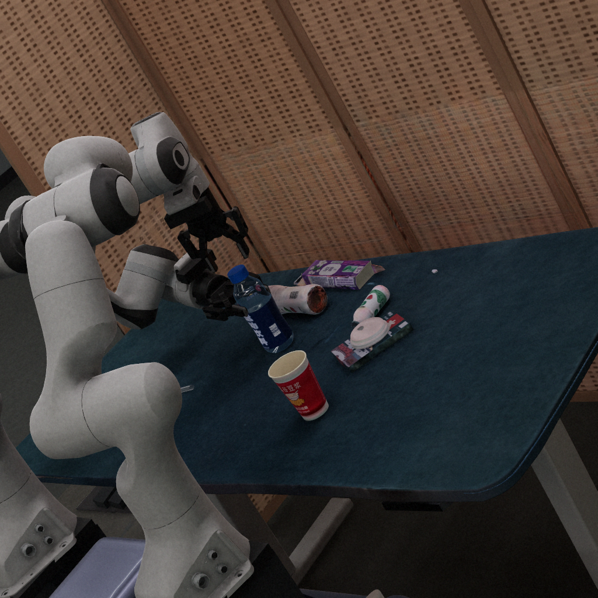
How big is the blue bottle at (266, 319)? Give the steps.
Actual size ≈ 17.3 cm
Edges: (242, 280), (284, 349)
Size in the image = √((284 - 242)² + (349 - 280)²) = 81 px
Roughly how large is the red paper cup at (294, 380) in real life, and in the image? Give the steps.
Actual size ≈ 13.1 cm
Edges: (283, 355), (312, 420)
Size in the image = √((312 - 283)² + (420 - 355)²) = 71 px
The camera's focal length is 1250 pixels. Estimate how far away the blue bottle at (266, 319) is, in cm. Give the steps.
Distance from the camera = focal length × actual size / size in the image = 1250 × 17.3 / 81 = 267.0 cm
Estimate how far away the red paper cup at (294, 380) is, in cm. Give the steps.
Distance from the camera = focal length × actual size / size in the image = 1250 × 13.1 / 71 = 230.6 cm
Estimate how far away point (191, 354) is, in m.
2.831
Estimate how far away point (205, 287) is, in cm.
264.3
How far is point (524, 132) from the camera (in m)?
2.755
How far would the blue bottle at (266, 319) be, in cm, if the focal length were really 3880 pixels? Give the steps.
Distance from the camera = focal length × actual size / size in the image = 3880 × 17.3 / 81 = 828.7 cm
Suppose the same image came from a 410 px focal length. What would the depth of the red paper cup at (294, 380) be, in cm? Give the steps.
Distance from the camera = focal length × actual size / size in the image = 410 × 13.1 / 71 = 75.6 cm
